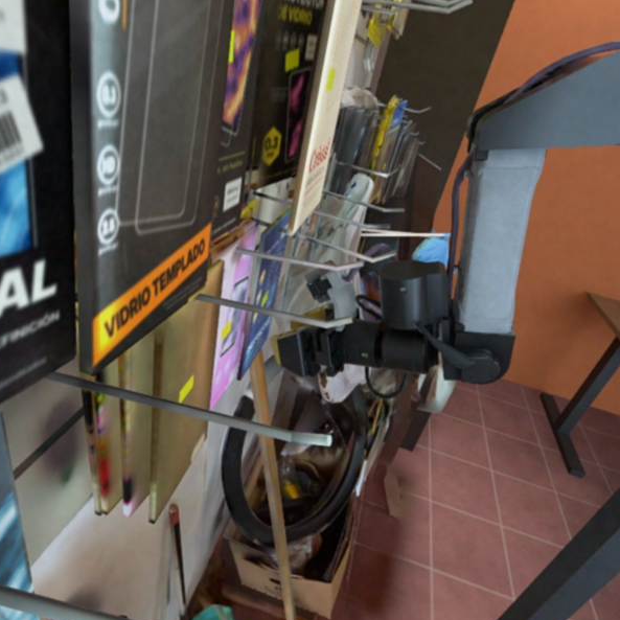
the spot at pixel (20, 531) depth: 18.4 cm
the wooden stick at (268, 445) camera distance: 70.4 cm
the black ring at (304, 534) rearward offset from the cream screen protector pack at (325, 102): 87.7 cm
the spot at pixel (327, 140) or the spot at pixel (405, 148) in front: The spot at pixel (327, 140)
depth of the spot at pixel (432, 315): 45.3 cm
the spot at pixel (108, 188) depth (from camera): 11.9 cm
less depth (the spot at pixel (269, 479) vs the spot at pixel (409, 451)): The spot at pixel (269, 479)
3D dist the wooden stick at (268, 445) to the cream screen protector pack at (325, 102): 56.3 cm
